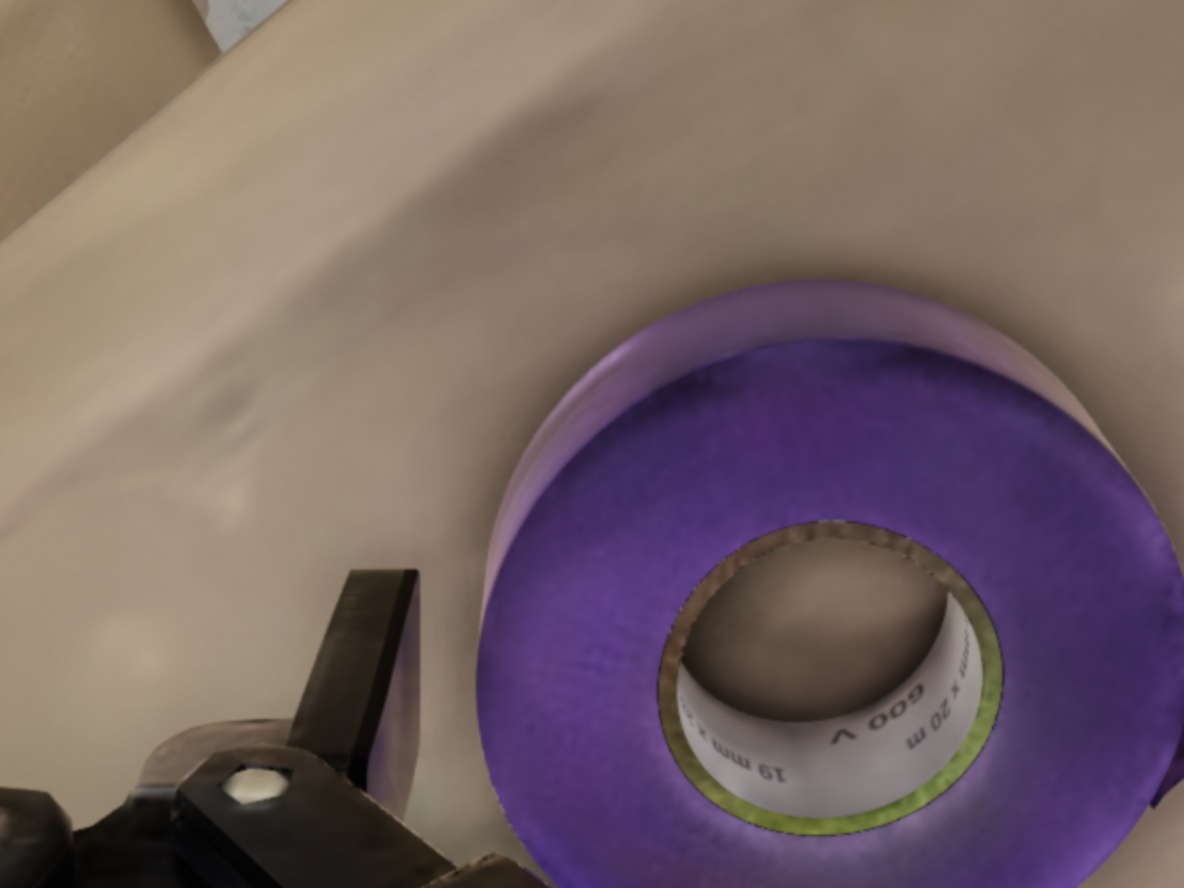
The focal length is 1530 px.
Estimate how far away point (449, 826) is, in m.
0.182
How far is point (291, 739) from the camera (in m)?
0.120
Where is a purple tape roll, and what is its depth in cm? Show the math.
Position in the image: (1019, 502)
Endpoints: (527, 850), (1102, 433)
Size in pixels = sqrt((1102 - 527)**2 + (850 - 433)**2) = 710 px
Real size ~ 7.1 cm
Distance = focal length * real size / size in pixels = 1530 * 7.1 / 710 = 15.3 cm
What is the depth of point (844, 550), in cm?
17.0
